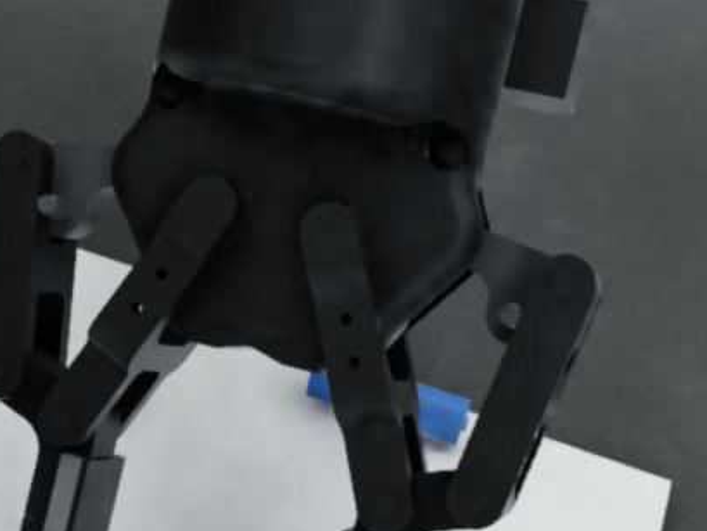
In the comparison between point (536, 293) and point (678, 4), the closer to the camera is point (536, 293).
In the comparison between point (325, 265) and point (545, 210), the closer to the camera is point (325, 265).
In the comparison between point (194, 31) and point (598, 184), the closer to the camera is point (194, 31).
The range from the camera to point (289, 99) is 31.5 cm.
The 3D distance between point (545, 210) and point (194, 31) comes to 31.1 cm.
